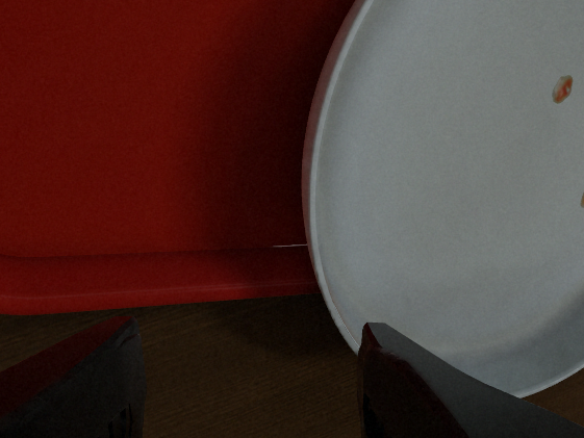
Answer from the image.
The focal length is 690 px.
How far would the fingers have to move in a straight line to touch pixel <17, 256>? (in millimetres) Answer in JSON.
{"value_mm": 113}
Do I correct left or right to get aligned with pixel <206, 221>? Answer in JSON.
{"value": "left"}
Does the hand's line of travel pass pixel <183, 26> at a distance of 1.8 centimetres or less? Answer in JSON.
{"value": false}
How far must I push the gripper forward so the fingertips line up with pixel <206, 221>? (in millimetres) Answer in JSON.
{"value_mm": 109}
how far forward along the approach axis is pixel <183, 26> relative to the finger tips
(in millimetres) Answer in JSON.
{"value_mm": 103}
